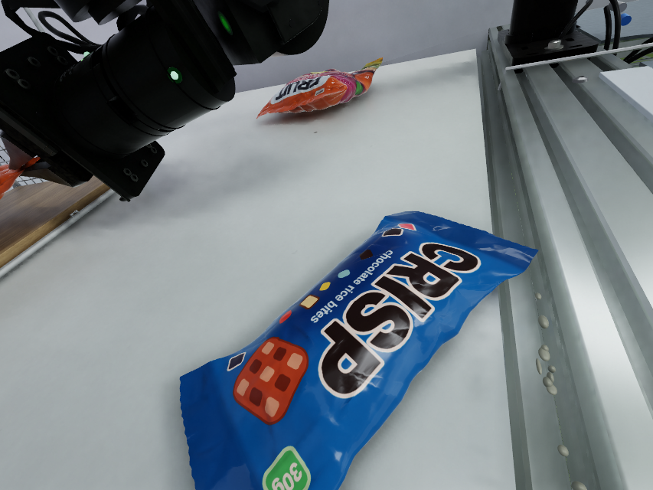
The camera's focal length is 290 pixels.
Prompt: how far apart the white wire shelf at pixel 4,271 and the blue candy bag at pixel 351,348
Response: 0.282 m

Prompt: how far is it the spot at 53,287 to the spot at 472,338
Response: 0.250 m

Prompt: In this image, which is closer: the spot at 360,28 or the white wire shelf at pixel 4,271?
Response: The white wire shelf at pixel 4,271

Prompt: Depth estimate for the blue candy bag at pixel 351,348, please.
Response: 0.086 m

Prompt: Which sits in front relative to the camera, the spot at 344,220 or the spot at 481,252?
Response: The spot at 481,252

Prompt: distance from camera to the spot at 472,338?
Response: 0.105 m

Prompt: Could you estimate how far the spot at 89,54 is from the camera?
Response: 0.170 m

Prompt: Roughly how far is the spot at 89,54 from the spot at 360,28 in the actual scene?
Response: 0.563 m

